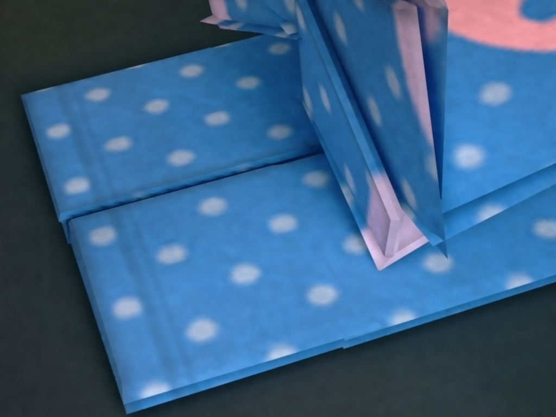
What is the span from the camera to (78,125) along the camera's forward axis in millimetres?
435

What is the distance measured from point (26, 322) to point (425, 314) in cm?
12.0

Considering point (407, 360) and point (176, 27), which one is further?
point (176, 27)

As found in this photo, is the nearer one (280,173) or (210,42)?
(280,173)

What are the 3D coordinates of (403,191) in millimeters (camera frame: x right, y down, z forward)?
(35, -5, 338)

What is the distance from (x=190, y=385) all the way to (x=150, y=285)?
0.130ft

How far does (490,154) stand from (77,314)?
13.2cm

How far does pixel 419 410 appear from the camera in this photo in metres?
0.325

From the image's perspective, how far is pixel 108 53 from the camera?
1.617ft

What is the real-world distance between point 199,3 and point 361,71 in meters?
0.198

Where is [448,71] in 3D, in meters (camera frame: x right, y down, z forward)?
(0.050, -0.040, 0.359)

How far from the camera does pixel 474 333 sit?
346 mm

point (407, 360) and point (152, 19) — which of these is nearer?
point (407, 360)

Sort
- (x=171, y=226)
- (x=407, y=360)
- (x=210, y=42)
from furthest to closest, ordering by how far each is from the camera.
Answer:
1. (x=210, y=42)
2. (x=171, y=226)
3. (x=407, y=360)

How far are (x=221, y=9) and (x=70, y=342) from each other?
0.427ft

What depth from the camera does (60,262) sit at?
1.277 ft

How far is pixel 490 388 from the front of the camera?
1.079ft

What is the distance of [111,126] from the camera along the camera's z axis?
0.433 m

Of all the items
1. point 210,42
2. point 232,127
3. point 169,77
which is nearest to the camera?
point 232,127

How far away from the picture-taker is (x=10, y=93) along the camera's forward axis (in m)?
0.475

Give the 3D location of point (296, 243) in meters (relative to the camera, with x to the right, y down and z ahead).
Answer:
(0.006, 0.011, 0.371)

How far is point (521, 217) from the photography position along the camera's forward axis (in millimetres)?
370
